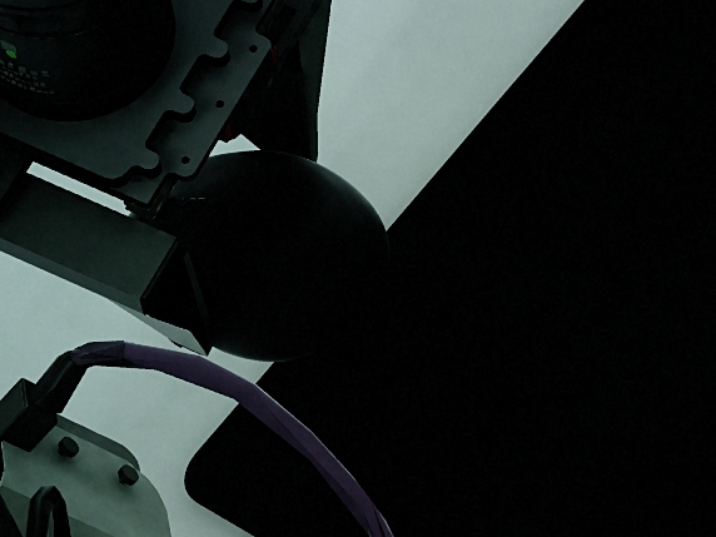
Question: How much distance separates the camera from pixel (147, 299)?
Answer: 102.9 cm.

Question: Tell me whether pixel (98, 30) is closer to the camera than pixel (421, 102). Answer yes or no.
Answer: Yes.

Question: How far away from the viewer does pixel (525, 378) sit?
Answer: 110.4 cm.

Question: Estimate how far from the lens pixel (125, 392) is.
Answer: 118.7 cm.

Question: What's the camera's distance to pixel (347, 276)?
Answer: 107.5 cm.

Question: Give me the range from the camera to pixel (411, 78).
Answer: 121.9 cm.

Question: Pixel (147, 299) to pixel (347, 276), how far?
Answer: 7.3 cm.

